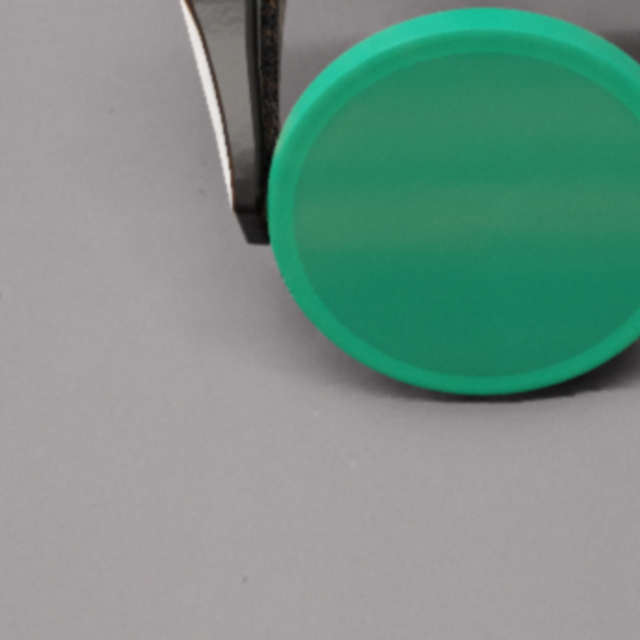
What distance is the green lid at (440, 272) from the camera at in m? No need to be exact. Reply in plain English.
Depth: 0.37 m.
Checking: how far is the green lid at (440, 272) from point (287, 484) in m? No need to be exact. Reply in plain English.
Around 0.06 m.
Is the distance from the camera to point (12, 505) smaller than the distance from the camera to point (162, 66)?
Yep
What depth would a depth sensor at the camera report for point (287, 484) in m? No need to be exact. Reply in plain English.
Point (287, 484) sits about 0.38 m away.
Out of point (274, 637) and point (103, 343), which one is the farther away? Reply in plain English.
Point (103, 343), it's more distant.
